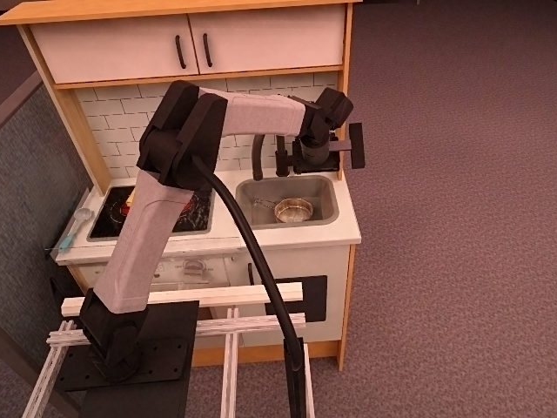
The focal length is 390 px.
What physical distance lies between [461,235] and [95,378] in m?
1.525

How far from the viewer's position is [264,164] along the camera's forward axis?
1.038 metres

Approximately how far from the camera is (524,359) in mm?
1261

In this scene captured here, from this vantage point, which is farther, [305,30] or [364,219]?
[364,219]

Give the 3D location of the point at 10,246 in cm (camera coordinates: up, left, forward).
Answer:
(-7.9, 56.0, 82.6)

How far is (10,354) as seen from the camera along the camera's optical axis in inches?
32.34

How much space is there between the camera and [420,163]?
208.2cm

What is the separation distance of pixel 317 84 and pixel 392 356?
0.926 metres

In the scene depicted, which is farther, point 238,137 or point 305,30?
point 238,137

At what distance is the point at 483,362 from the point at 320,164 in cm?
94.4

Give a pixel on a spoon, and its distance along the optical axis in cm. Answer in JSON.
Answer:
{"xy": [81, 218], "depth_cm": 93.4}

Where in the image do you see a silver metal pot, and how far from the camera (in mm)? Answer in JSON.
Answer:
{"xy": [294, 207], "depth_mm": 1016}

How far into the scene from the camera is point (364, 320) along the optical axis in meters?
1.404

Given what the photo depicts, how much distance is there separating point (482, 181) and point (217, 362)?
60.30 inches

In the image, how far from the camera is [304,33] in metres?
0.758

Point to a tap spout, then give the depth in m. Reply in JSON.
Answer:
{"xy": [254, 151], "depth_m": 0.847}

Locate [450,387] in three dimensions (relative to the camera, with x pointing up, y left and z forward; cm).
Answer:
(-55.9, -54.1, 121.2)

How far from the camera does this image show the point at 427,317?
4.584 feet

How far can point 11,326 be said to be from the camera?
32.06 inches
